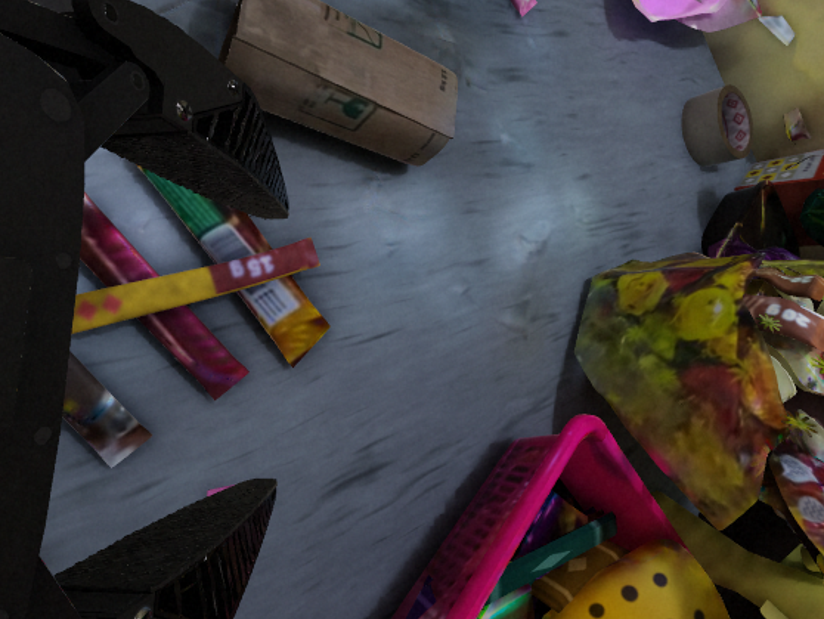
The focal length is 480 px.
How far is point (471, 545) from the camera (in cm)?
33.2
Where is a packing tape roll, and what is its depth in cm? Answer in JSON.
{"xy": [725, 108], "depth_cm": 63.2}
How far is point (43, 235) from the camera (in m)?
0.066
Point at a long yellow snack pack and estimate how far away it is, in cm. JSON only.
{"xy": [95, 309], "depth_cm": 23.4}
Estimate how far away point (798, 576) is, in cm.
40.2
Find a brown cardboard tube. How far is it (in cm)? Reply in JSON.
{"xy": [389, 81], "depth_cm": 30.3}
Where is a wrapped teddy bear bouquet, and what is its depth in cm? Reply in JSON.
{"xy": [685, 368], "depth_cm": 36.8}
